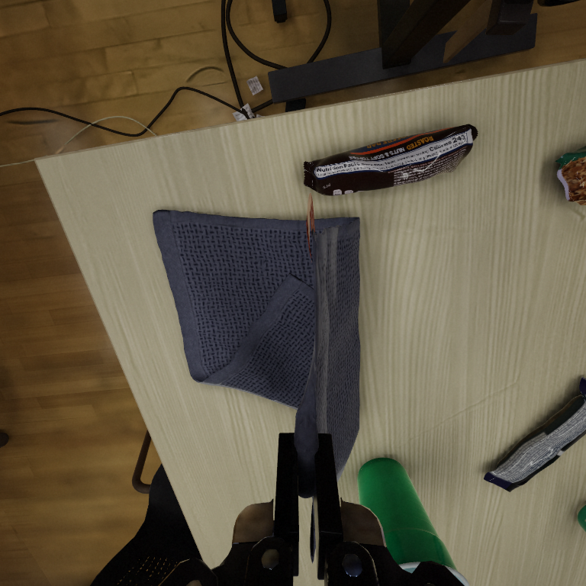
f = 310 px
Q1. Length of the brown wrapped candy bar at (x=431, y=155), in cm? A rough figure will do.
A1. 12 centimetres

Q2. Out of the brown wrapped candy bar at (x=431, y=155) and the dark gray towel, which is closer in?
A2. the brown wrapped candy bar

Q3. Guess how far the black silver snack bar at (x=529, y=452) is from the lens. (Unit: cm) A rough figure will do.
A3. 34 centimetres

